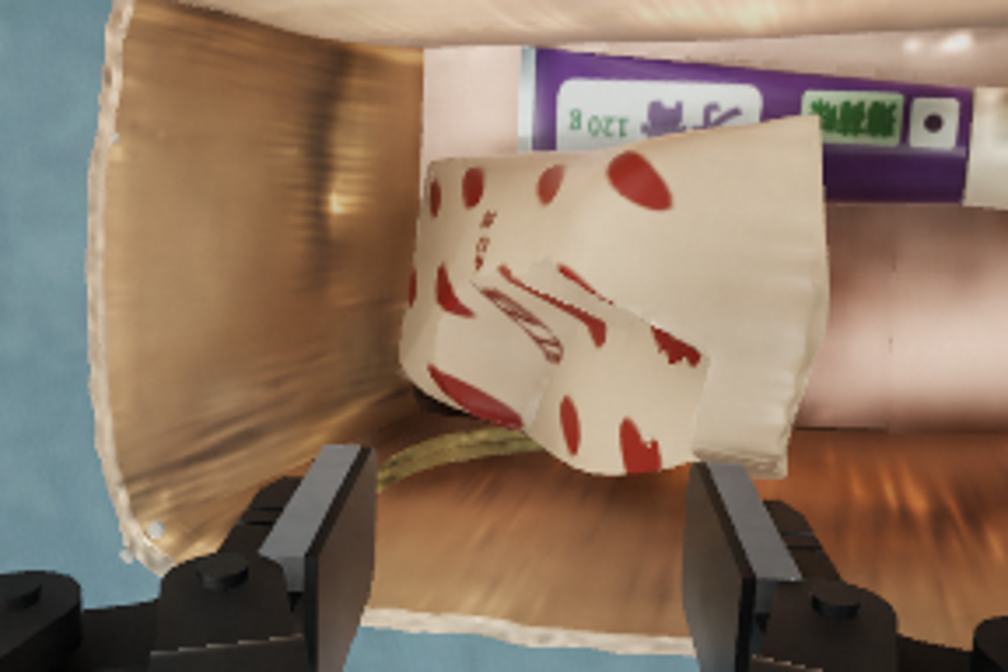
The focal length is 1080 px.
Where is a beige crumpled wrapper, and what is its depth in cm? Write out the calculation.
Position in the image: (621, 372)
Edges: (612, 147), (612, 476)
Size in the image = 476 - 147 = 329 px
True size: about 7.5 cm
Depth = focal length * true size / size in the image = 1080 * 7.5 / 329 = 24.6 cm
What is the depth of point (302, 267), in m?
0.293
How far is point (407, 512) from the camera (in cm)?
26.7
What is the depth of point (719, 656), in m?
0.126
